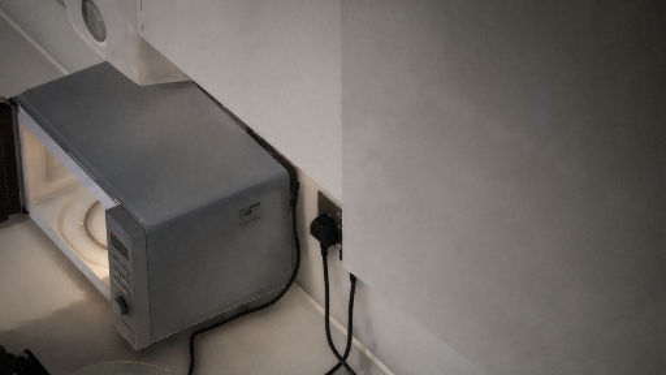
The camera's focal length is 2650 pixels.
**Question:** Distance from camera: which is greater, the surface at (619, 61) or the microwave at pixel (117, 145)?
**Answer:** The microwave at pixel (117, 145).

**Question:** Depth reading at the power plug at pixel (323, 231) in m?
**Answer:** 4.21m.

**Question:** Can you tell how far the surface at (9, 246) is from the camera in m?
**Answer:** 4.50m.

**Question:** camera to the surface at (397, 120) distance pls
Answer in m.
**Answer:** 3.20m.

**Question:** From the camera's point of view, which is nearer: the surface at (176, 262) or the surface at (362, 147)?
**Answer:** The surface at (362, 147).

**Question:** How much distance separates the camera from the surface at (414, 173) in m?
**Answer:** 3.22m.

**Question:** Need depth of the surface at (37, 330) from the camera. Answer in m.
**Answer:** 4.33m.

